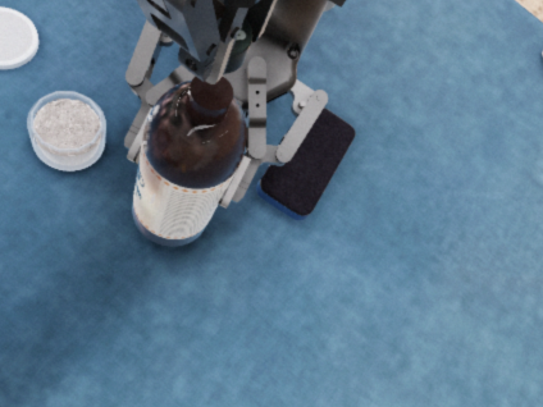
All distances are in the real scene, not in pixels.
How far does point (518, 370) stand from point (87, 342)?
1.269 ft

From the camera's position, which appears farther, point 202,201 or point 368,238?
point 368,238

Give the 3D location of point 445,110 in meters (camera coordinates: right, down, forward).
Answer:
(0.190, -0.102, 0.595)

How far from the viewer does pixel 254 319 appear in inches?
17.76

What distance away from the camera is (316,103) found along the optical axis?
38.5 centimetres

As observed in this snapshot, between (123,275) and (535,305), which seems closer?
(123,275)

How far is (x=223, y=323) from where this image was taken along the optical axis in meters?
0.44

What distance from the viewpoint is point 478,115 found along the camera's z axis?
1.989ft

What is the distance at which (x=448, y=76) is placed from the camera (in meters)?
0.61

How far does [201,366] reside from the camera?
1.396ft

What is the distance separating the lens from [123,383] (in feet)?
1.33

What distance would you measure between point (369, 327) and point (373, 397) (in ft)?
0.20

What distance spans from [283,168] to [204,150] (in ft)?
0.60

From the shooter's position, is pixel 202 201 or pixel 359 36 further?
pixel 359 36

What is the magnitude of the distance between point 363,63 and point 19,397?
1.471ft

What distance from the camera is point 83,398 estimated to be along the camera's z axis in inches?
15.52

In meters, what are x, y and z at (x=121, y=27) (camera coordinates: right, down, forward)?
(-0.142, -0.166, 0.516)
